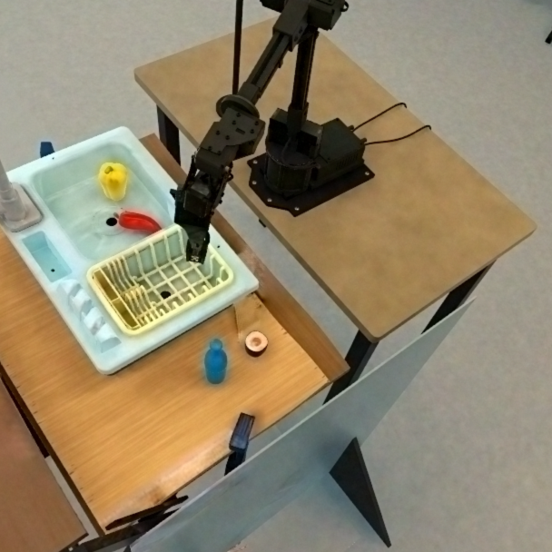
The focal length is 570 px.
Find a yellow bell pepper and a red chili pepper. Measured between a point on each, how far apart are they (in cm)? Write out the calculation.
Yellow bell pepper: at (116, 178), depth ≈ 91.5 cm
Red chili pepper: at (128, 222), depth ≈ 92.4 cm
Difference in the image plane ≈ 7.2 cm
Depth difference = 92.4 - 91.5 = 0.9 cm
Straight-line distance = sqrt(difference in the image plane^2 + depth difference^2) = sqrt(7.2^2 + 0.9^2) = 7.3 cm
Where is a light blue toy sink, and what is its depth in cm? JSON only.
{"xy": [71, 196], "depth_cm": 96.5}
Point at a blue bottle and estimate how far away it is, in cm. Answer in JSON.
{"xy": [218, 376], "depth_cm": 82.8}
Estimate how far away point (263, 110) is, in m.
1.190
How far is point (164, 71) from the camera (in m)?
1.212
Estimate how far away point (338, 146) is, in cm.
107.7
